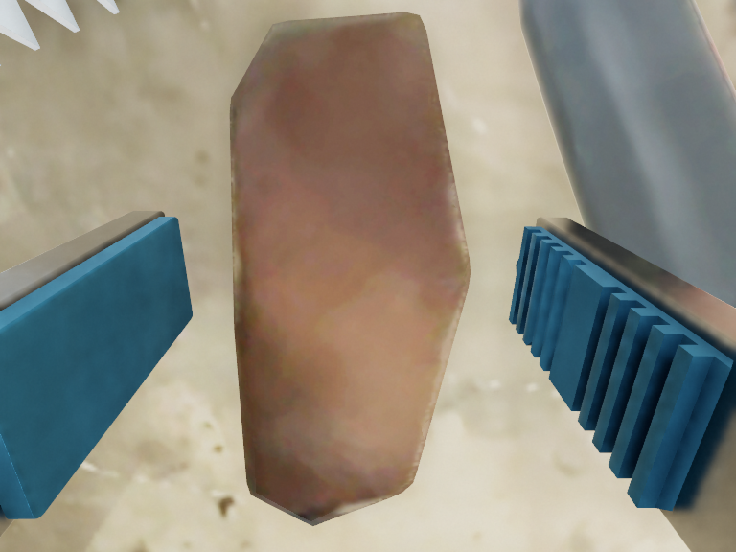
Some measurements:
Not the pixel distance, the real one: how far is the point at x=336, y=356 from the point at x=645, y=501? 0.063 m
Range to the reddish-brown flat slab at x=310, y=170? 0.092 m
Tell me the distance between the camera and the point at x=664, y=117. 0.070 m
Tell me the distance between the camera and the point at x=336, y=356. 0.097 m
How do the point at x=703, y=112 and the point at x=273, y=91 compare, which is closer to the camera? the point at x=703, y=112
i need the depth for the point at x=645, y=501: 0.047 m
